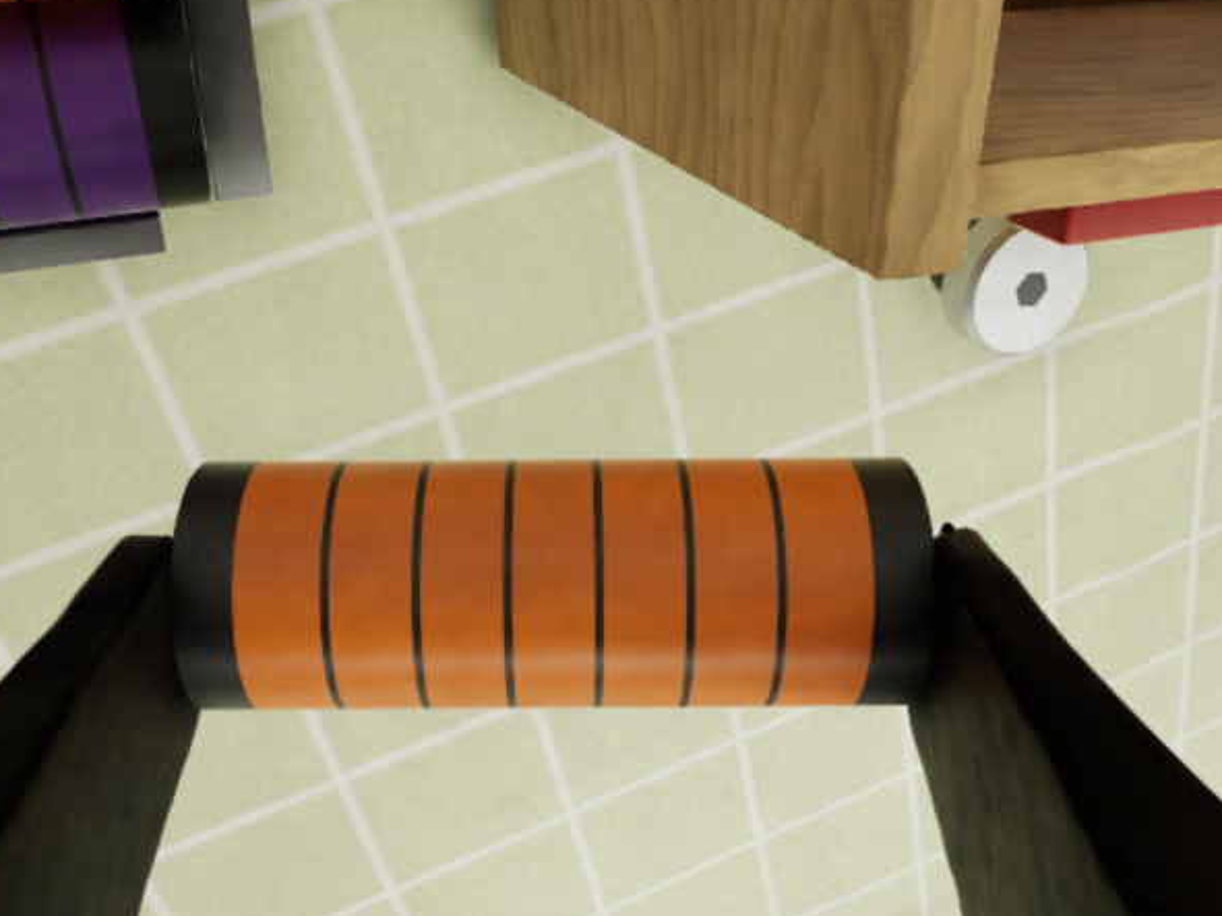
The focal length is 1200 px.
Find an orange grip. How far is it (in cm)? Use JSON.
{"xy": [637, 557], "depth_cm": 13.2}
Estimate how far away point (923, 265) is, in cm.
11.0
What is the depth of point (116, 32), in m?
0.147
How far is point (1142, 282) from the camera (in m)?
0.283
